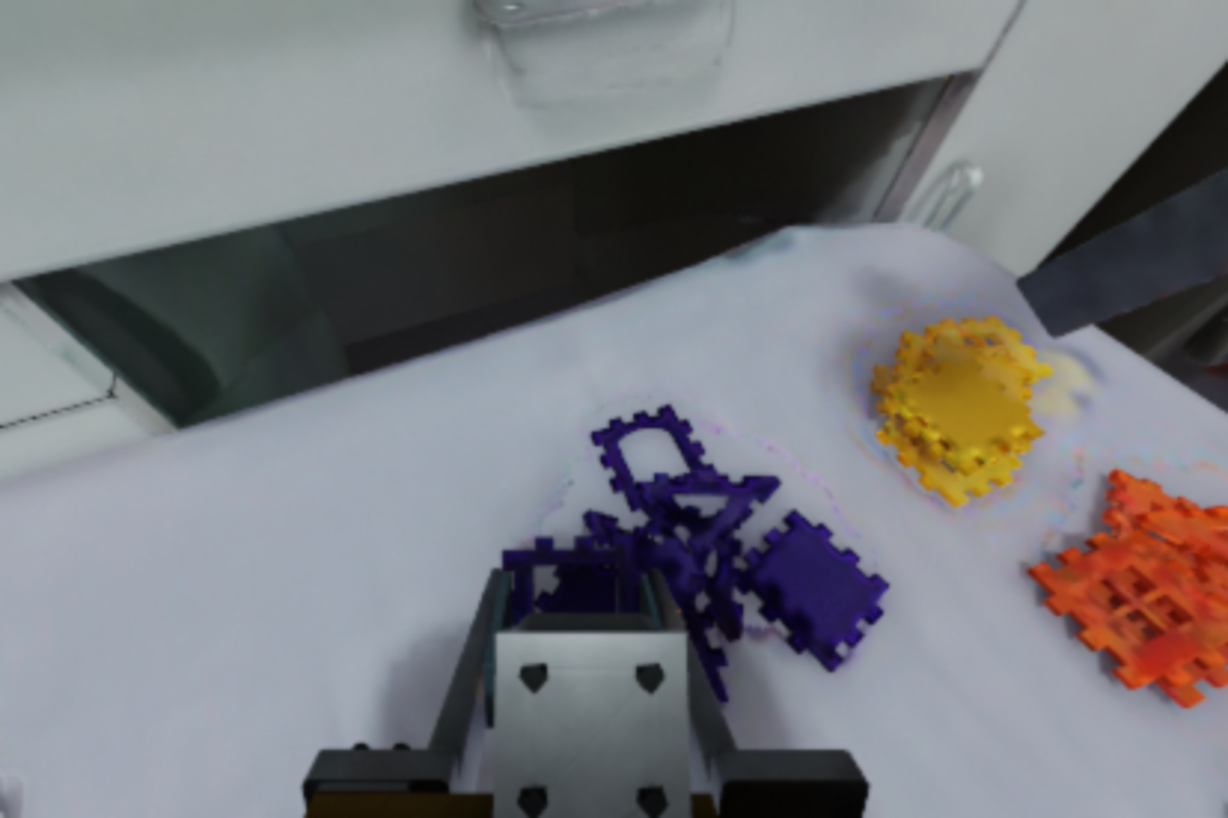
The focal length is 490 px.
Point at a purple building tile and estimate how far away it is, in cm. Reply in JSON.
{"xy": [700, 539], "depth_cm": 20.9}
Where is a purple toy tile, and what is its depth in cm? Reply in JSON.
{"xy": [732, 632], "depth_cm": 19.2}
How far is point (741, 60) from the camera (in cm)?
22.5
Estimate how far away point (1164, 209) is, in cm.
12.7
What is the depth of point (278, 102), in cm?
17.0
